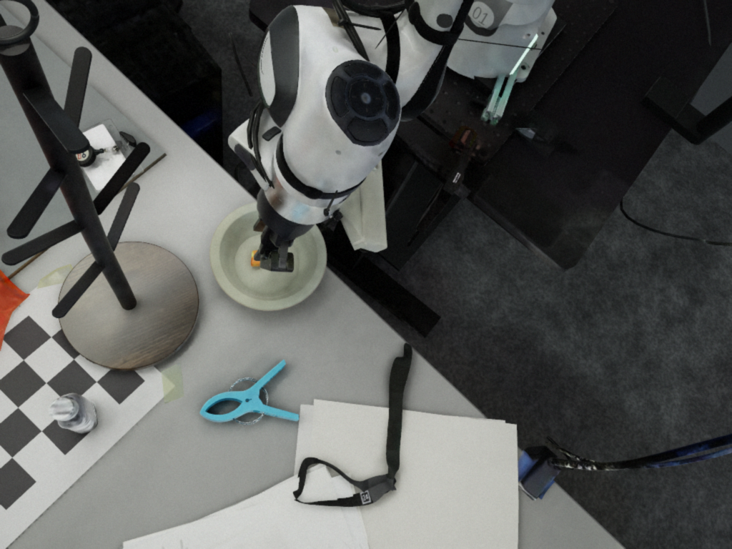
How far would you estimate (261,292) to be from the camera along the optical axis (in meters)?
0.832

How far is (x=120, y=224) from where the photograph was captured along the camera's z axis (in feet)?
2.057

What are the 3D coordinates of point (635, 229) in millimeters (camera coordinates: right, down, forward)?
(857, -142, 1929)

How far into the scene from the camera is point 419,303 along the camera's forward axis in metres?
1.618

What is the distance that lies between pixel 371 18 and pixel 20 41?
339mm

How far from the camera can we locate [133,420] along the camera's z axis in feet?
2.450

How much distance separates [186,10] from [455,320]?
1232mm

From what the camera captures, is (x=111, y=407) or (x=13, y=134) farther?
(x=13, y=134)

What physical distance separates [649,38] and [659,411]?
111.1 cm

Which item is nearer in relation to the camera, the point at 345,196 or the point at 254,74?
the point at 345,196

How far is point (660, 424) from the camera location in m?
1.725

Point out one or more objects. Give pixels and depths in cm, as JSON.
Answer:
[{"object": "black lanyard", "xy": [374, 490], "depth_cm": 77.1}, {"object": "paper sheet", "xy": [357, 536], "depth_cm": 75.6}, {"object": "small grey bottle", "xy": [83, 416], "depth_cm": 67.6}, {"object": "blue clip", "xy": [267, 410], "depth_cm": 76.4}, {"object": "stand", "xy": [114, 304], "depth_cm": 77.2}]

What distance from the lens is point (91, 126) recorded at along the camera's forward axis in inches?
33.63

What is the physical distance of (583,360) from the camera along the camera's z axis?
5.706 ft

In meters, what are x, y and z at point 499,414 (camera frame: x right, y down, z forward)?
(0.359, 0.378, 1.632)

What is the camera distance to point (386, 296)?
5.263 feet

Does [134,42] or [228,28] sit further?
[228,28]

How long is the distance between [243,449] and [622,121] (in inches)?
30.24
